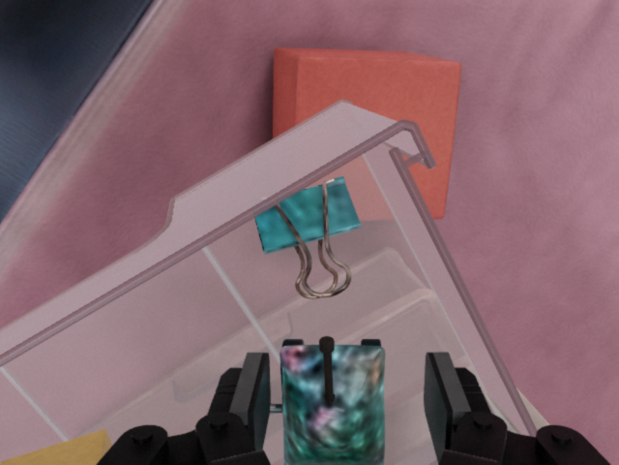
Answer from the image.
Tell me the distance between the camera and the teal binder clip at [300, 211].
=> 0.208 m
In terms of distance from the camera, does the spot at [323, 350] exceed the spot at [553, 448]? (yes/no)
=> yes
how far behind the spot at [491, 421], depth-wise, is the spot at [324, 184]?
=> 0.044 m
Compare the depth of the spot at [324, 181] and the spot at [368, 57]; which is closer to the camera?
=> the spot at [324, 181]
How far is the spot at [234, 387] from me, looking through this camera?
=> 0.197 m
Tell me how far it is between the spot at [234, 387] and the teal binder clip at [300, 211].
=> 0.057 m
